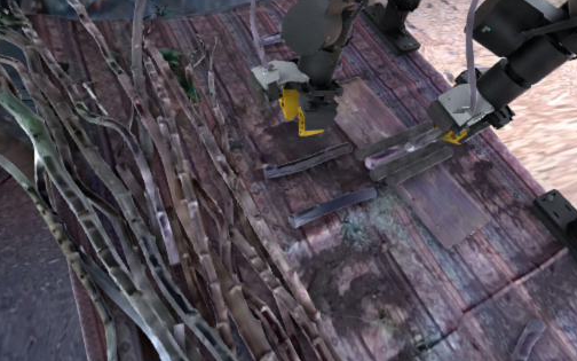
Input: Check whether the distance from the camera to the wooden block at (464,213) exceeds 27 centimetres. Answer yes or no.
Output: yes
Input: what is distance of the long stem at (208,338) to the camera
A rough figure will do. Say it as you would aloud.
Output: forty-two centimetres
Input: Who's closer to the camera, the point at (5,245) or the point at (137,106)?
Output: the point at (137,106)
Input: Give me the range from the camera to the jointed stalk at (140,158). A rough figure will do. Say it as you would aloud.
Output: fifty-five centimetres
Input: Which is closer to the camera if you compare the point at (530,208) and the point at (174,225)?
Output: the point at (174,225)
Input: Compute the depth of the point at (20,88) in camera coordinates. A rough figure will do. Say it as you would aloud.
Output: one hundred seventy-two centimetres
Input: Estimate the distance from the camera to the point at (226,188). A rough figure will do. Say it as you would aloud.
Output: fifty-nine centimetres
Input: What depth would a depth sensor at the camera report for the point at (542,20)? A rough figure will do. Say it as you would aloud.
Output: forty-one centimetres
